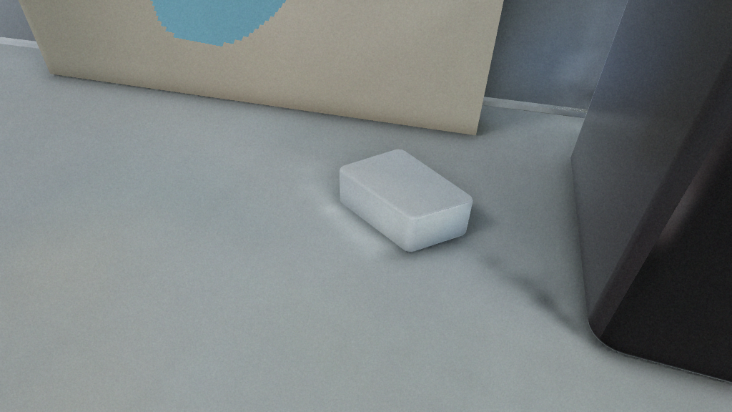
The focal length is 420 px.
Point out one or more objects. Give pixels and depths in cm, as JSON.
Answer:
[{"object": "white block", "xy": [377, 181], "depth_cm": 13.7}]

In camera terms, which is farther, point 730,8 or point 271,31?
point 271,31

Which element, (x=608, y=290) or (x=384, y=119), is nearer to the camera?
(x=608, y=290)

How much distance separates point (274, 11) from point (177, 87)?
74 millimetres

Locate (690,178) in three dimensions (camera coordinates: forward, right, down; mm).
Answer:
(76, 59, -5)

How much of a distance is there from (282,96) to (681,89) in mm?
167

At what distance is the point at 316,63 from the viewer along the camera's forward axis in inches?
7.65

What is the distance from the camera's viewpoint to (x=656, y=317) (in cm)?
9.2

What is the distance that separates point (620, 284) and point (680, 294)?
0.011 metres

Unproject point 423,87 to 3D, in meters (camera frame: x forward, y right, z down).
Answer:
(0.188, 0.026, -0.053)

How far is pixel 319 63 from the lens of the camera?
19.4 centimetres

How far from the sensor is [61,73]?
0.238 metres

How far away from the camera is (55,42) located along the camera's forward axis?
8.92 inches

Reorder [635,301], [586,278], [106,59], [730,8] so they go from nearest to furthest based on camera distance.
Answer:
[730,8]
[635,301]
[586,278]
[106,59]

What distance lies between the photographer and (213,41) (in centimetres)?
20.1

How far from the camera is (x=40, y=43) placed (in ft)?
0.753

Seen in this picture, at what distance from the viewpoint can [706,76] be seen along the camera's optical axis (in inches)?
2.91

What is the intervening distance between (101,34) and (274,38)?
0.098 m
